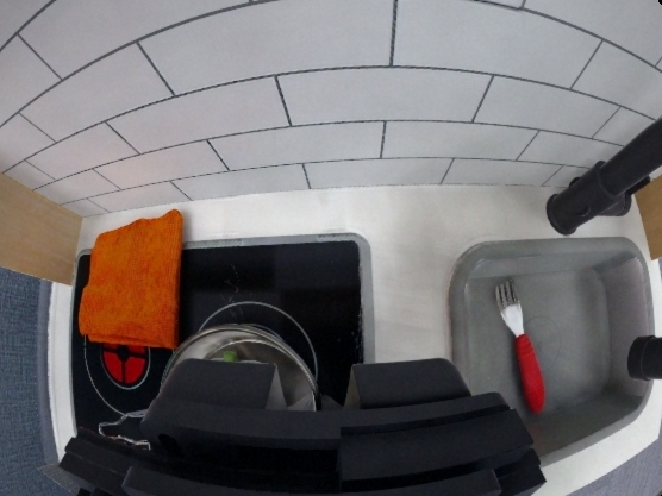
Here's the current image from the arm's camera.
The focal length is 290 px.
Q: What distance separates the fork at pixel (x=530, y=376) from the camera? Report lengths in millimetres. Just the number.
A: 207
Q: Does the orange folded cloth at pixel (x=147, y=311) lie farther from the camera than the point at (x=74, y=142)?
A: Yes
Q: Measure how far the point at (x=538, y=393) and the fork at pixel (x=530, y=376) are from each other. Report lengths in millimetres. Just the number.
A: 22
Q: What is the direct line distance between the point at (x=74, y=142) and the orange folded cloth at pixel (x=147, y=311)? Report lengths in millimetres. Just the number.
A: 131
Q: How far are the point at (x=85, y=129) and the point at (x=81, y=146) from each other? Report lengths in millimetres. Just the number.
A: 22
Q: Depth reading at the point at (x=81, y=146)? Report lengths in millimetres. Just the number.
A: 128
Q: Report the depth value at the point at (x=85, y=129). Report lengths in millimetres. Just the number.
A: 114
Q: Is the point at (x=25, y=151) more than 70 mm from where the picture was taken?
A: Yes
